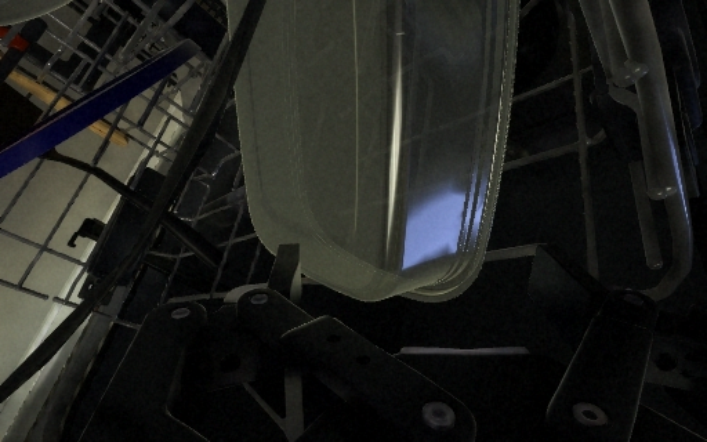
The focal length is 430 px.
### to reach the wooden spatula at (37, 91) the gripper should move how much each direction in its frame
12.5 inches left, 1.8 inches up and 11.2 inches forward

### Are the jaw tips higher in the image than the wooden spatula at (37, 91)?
no

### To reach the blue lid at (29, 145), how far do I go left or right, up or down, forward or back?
6.7 inches left, 1.4 inches up and 1.7 inches forward

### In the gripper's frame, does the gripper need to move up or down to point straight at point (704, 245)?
down

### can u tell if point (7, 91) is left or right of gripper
left

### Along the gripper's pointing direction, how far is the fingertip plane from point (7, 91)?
11.0 inches

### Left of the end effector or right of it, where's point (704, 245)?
right

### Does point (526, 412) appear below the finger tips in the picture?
yes

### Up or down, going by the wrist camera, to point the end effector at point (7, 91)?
up

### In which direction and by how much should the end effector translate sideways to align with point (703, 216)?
6.6 inches right

